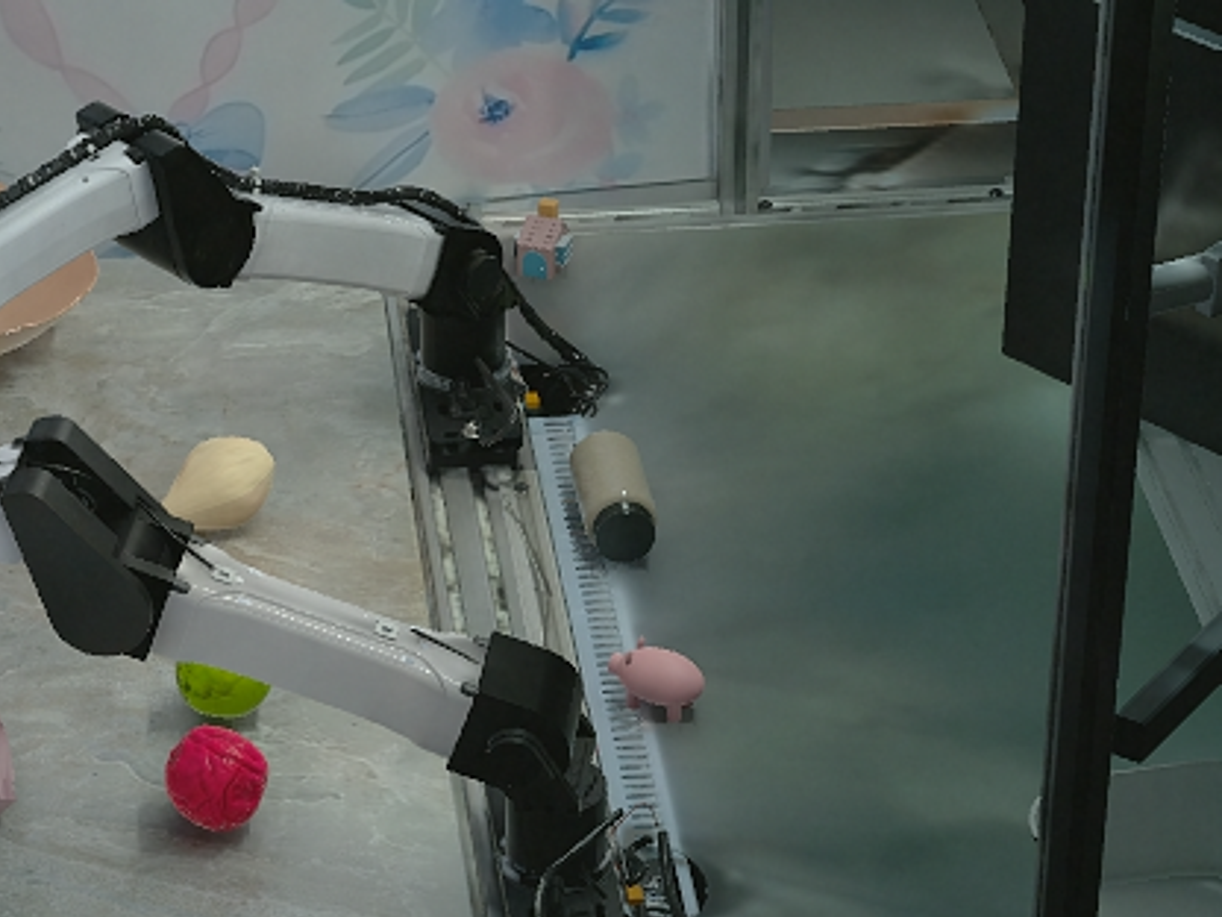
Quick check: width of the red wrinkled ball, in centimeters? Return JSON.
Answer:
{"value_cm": 6}
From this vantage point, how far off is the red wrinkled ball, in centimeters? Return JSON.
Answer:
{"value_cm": 281}
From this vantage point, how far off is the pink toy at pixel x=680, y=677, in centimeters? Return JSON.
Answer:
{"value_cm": 292}
